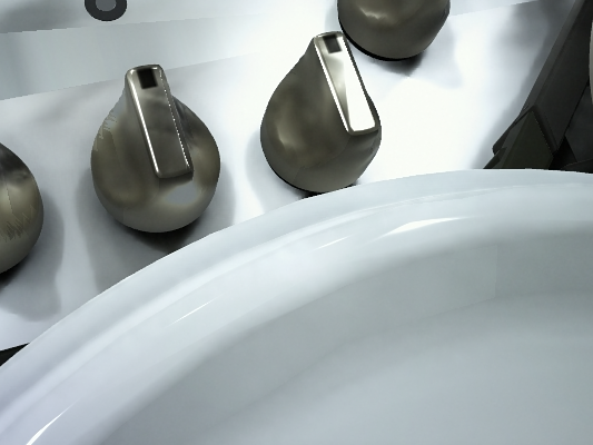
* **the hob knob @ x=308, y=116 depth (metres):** 0.263
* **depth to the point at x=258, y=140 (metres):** 0.290
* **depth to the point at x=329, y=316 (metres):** 0.094
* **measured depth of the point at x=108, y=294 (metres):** 0.103
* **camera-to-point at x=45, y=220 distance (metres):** 0.263
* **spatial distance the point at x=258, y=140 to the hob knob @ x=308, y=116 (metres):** 0.033
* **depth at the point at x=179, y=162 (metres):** 0.227
